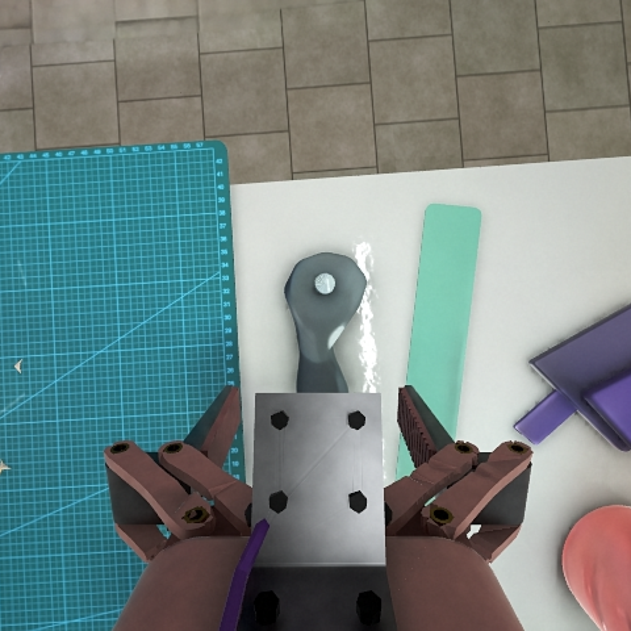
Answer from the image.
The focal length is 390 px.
**How does the arm need to move the fingertips, in the gripper frame, to reach the grey rotary cutter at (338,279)? I need it in mm.**
My fingers reach the grey rotary cutter once I move 14 mm right, 50 mm up and 86 mm forward.

**How does the arm need to move the fingertips, in the gripper frame, to reach the green ruler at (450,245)? I need it in mm.**
My fingers reach the green ruler once I move 102 mm right, 74 mm up and 107 mm forward.

**How does the arm need to move the fingertips, in the gripper frame, to reach pixel (387,331)? I need it in mm.**
My fingers reach pixel (387,331) once I move 53 mm right, 8 mm up and 92 mm forward.

